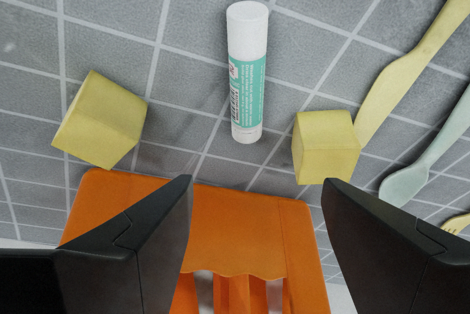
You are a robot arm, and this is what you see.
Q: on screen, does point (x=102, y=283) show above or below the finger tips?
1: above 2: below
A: 2
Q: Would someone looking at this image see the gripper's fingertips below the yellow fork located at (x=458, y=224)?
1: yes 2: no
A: 2
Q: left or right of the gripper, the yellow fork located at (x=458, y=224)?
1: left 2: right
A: 2
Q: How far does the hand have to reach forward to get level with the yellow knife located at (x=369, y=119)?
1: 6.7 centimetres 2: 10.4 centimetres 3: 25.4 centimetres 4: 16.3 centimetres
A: 2
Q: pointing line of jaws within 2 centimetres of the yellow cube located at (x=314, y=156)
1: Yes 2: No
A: 2
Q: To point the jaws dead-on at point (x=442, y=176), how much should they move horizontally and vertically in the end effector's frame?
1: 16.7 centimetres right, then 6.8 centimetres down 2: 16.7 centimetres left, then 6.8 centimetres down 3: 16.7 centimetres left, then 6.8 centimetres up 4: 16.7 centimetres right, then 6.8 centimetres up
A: 1
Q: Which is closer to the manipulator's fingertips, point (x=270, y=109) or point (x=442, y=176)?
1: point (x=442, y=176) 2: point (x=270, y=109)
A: 2
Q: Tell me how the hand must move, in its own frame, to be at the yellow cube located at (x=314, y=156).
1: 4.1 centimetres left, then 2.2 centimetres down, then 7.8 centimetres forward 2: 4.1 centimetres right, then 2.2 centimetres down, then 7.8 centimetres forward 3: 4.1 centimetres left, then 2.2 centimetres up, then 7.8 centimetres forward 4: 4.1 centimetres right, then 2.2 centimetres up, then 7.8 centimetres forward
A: 2
